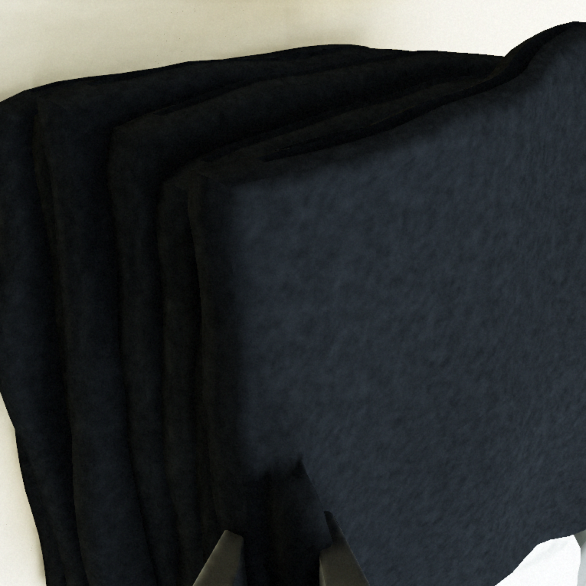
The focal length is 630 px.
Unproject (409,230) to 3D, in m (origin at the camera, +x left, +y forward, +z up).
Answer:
(-0.022, 0.118, 0.012)

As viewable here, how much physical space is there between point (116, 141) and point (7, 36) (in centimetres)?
5.5

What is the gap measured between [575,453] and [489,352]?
77mm

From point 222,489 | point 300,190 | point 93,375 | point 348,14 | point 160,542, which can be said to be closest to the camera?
point 300,190

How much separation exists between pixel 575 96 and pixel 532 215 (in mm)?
32

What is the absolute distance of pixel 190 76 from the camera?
0.442 ft

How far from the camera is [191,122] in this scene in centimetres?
12.5

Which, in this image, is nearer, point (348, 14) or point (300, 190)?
point (300, 190)

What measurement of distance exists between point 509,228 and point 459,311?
0.02 m

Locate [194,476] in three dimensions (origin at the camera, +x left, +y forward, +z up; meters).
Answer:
(0.023, 0.147, -0.043)

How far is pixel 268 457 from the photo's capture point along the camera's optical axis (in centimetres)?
11.3

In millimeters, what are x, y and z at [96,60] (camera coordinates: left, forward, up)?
(53, 168, 62)

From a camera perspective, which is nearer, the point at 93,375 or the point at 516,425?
the point at 93,375

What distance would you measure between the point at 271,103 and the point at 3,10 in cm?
7.1

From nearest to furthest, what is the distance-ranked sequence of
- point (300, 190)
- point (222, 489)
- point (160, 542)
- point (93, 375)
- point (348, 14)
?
point (300, 190)
point (222, 489)
point (93, 375)
point (160, 542)
point (348, 14)

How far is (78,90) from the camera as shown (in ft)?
0.40

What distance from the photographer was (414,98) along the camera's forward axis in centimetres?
15.3

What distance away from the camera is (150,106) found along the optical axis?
0.425 feet

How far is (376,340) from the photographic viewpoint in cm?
12.5

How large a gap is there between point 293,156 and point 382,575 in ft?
0.38

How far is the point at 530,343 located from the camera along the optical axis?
166mm

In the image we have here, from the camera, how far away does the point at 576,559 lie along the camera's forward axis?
1.022ft

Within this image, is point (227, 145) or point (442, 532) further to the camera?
point (442, 532)
